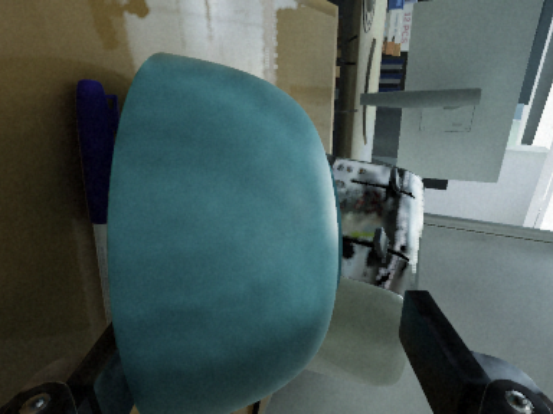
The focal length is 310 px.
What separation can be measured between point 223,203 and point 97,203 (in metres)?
0.09

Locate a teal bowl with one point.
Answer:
(209,302)

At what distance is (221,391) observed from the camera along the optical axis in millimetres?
100

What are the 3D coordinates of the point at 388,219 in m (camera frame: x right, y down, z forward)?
(0.147, 0.016, 0.404)

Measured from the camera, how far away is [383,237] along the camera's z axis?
35.9 centimetres

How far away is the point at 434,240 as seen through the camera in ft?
2.98

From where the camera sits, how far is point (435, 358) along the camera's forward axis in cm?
8.3

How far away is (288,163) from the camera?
101 millimetres

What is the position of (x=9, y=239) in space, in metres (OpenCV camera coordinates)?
(-0.104, 0.013, 0.125)

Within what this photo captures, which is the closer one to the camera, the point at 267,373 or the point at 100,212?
the point at 267,373

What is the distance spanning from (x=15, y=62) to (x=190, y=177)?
91 millimetres

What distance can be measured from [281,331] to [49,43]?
0.469 ft

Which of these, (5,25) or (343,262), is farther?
(343,262)

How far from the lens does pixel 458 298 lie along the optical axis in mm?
694

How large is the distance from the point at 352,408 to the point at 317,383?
0.07 meters

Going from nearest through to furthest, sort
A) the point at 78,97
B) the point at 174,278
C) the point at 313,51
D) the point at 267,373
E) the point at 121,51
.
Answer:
the point at 174,278 → the point at 267,373 → the point at 78,97 → the point at 121,51 → the point at 313,51

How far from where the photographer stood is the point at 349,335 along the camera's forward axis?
37.6 centimetres

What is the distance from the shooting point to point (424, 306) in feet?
0.31
